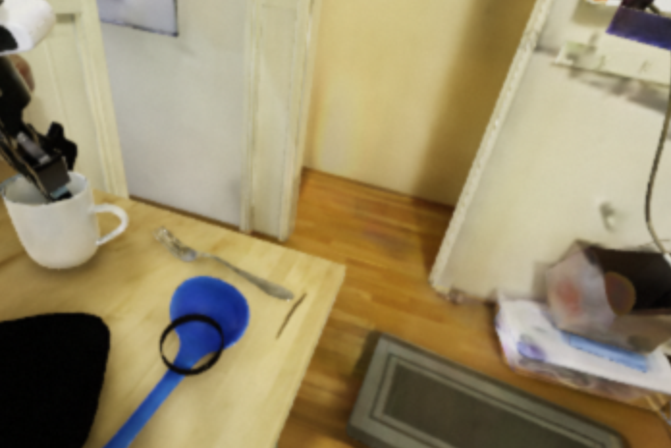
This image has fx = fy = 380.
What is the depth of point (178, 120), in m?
1.93
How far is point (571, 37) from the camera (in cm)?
130.2
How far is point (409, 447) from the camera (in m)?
1.26
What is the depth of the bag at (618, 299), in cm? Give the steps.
Actual size ~ 49.3 cm
Opposite edges: (584, 249), (653, 349)
Apparent size = sqrt((653 - 584)**2 + (349 - 249)**2) = 121 px
Depth = focal length * actual size / apparent size = 380 * 49.3 / 121 = 154.8 cm
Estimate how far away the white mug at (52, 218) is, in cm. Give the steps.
Actual size ~ 9.4 cm
Opposite edges: (22, 243), (90, 187)
Apparent size = sqrt((90 - 22)**2 + (243 - 187)**2) = 88 px
Depth = focal length * actual size / apparent size = 380 * 9.4 / 88 = 40.6 cm
